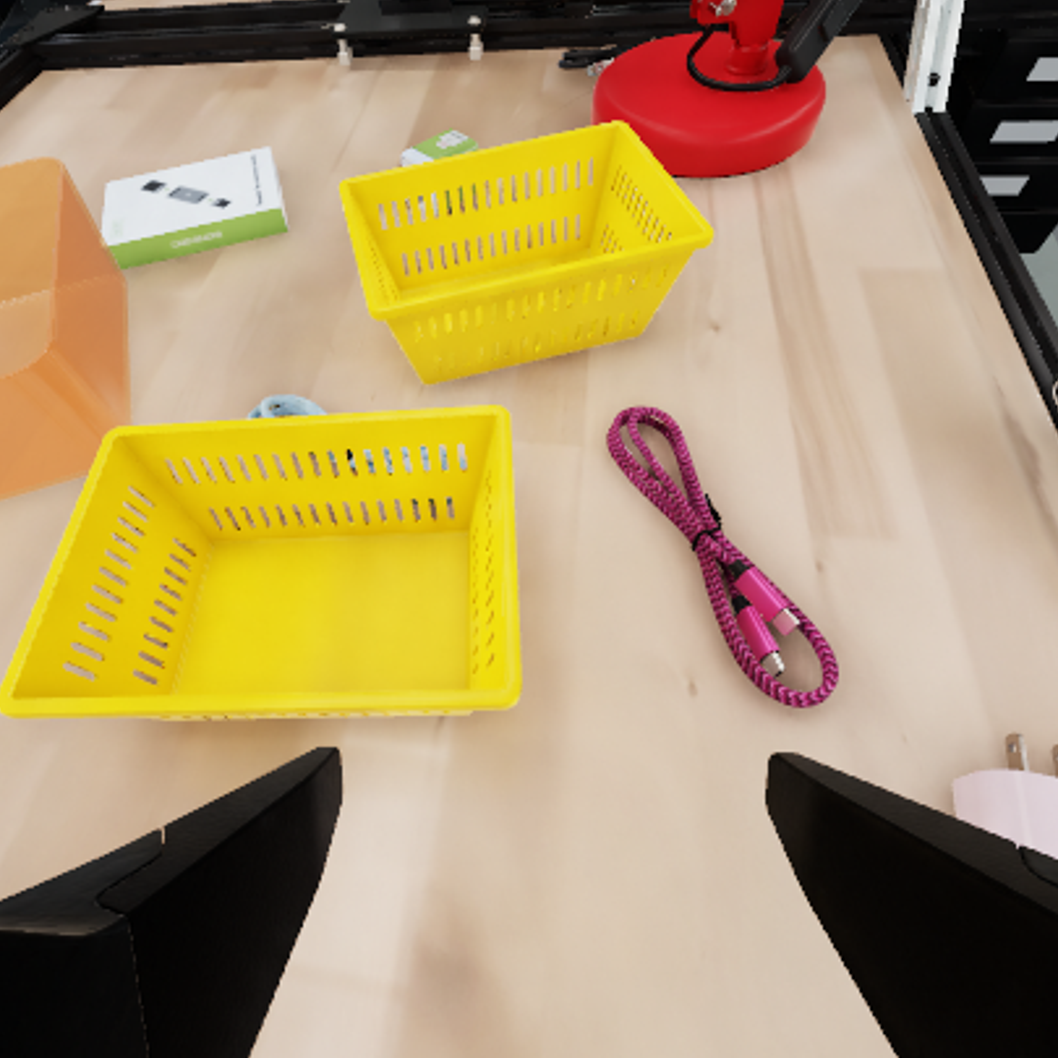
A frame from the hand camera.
[request] What's the actual width of the yellow bin located at [599, 306]? Give it in cm. Format: JSON
[reply] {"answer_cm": 15.2}
[request] Which is at a greater distance from the camera, the red desk lamp located at [711, 134] or the yellow bin located at [599, 306]? Format: JSON
[reply] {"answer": "red desk lamp"}
[request] Depth of the magenta bundled braided cable located at [714, 542] from the viewer? Give it in cm. Format: JSON
[reply] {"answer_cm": 23.4}
